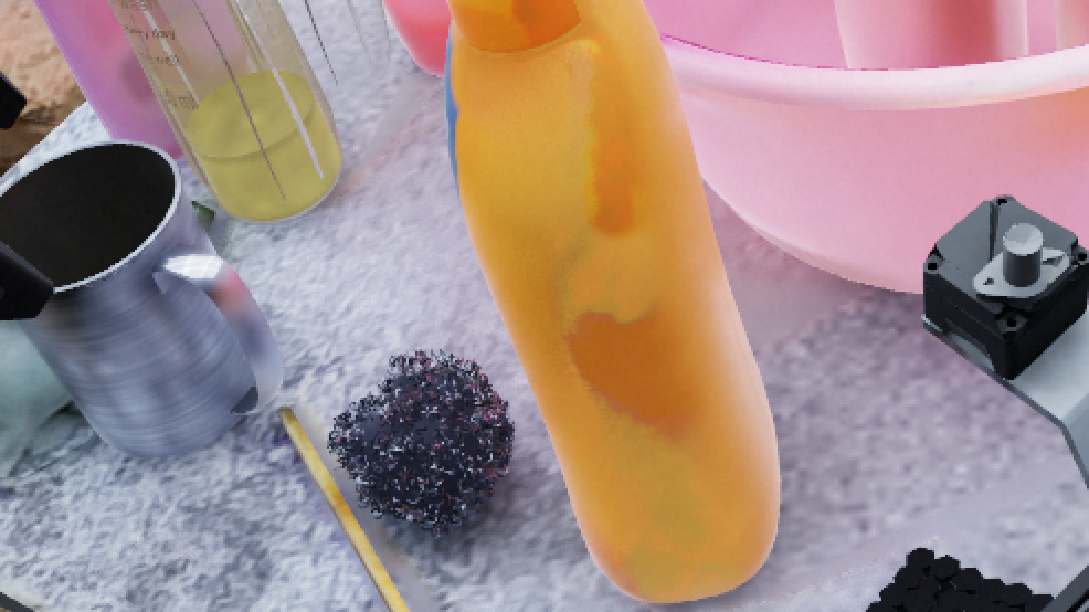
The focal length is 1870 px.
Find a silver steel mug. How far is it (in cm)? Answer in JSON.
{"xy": [195, 339], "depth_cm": 68.6}
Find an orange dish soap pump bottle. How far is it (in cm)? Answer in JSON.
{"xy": [571, 169], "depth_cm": 47.8}
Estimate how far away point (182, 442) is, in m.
0.711
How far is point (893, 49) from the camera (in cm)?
67.0
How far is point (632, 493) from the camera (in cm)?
56.3
